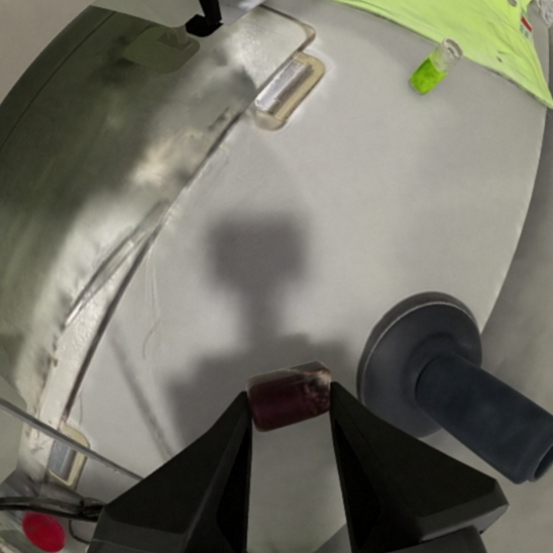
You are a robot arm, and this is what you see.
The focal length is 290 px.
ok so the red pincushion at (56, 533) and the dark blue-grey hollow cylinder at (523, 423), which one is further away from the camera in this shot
red pincushion
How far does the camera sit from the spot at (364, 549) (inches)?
2.1
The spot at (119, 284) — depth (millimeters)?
170
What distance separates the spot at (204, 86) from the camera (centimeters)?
17.4
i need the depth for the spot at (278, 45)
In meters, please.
0.179
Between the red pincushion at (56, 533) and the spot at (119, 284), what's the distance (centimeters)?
25.9
